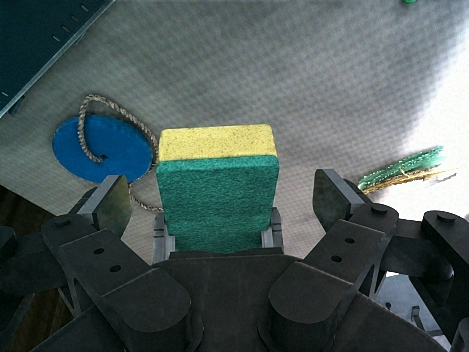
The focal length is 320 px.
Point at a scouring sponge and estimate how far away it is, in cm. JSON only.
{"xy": [229, 176], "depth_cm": 15.0}
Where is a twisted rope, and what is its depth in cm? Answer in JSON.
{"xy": [79, 128], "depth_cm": 31.4}
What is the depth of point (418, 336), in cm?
6.1
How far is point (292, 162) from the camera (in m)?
0.411
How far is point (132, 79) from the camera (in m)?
0.299
